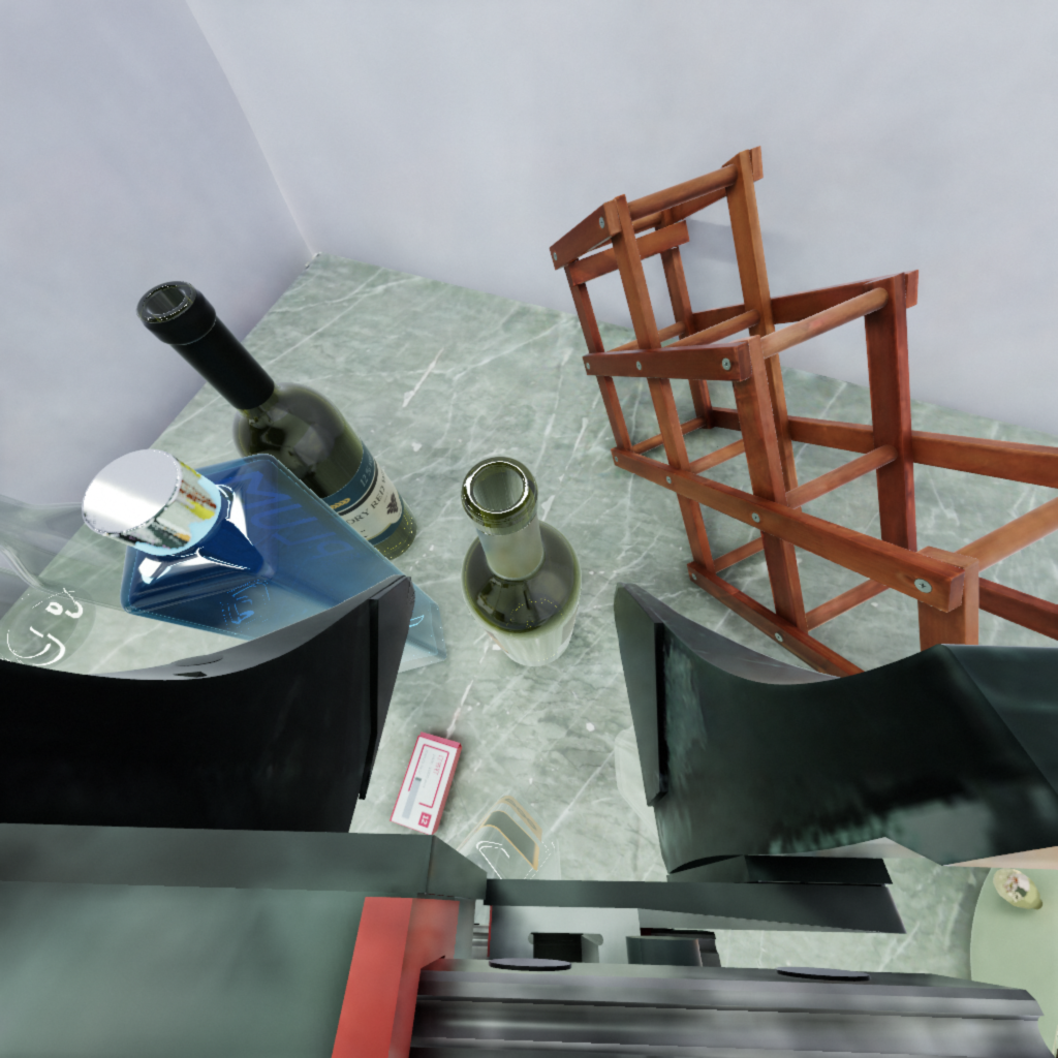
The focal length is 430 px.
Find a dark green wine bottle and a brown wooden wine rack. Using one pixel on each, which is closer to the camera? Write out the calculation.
Dark green wine bottle: pixel (529, 581), depth ≈ 22.2 cm
Brown wooden wine rack: pixel (946, 589), depth ≈ 18.9 cm
Comparison: 18.9 < 22.2
Answer: brown wooden wine rack
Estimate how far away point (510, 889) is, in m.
0.063
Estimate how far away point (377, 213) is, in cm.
59.4
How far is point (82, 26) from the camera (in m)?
0.404
